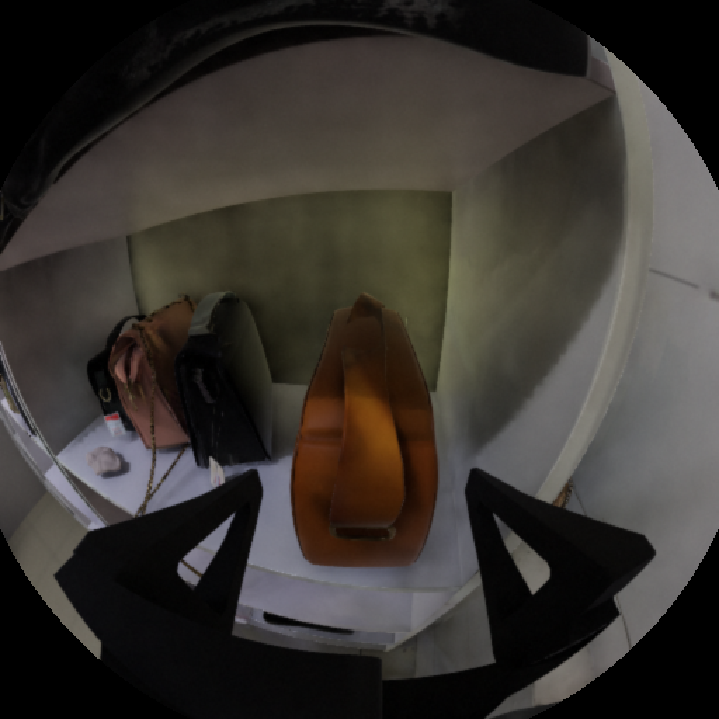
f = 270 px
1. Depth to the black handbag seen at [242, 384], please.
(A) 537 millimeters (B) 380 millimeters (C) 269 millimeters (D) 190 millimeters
C
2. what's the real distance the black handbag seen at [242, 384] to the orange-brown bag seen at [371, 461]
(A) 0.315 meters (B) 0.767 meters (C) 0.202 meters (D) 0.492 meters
C
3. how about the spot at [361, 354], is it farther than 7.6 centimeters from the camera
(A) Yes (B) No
A
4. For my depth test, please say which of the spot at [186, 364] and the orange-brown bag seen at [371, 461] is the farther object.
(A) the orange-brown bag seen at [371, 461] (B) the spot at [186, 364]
B
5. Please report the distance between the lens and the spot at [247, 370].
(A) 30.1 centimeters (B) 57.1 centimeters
A
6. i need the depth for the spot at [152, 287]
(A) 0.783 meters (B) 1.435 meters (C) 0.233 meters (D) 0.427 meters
D
